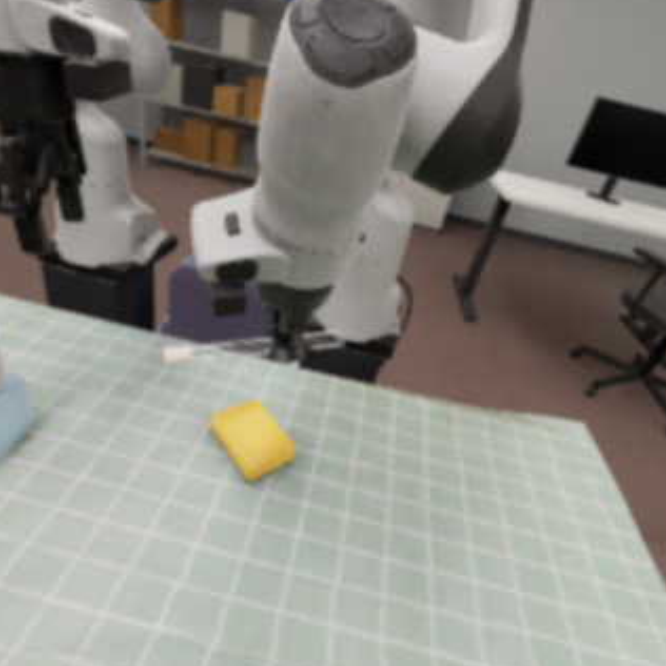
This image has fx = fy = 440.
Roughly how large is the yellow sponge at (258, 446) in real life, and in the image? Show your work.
True size ~ 9.9 cm
Edge pixels: (231, 407), (276, 470)
Size in the image = sqrt((276 - 231)**2 + (470 - 407)**2) = 77 px
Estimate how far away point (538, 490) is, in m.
0.585
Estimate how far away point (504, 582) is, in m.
0.465
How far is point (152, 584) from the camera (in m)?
0.394
